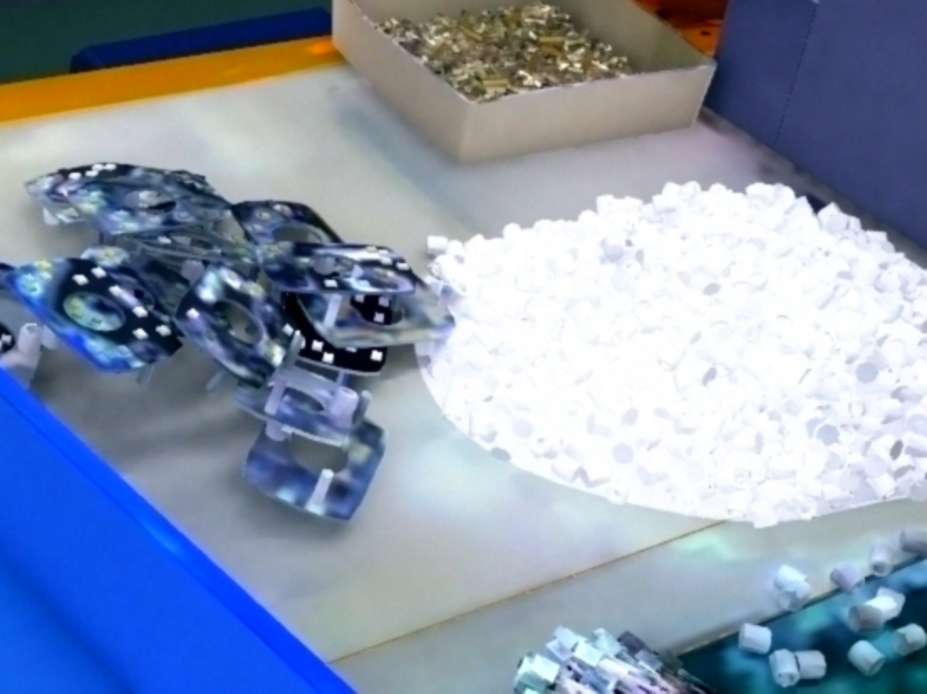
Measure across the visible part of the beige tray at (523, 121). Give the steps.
Physical span ≈ 16.8 cm
Opposite edges: (363, 77), (683, 35)
Span in the image = √((683 - 363)² + (77 - 35)²) = 323 px
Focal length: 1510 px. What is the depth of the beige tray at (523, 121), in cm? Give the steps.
Distance = focal length · physical span / span in the image = 1510 · 16.8 / 323 = 78.5 cm
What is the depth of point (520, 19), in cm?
82.3
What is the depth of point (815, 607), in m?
0.51
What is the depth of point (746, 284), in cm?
56.7
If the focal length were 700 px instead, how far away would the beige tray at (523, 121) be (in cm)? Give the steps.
Distance = focal length · physical span / span in the image = 700 · 16.8 / 323 = 36.4 cm
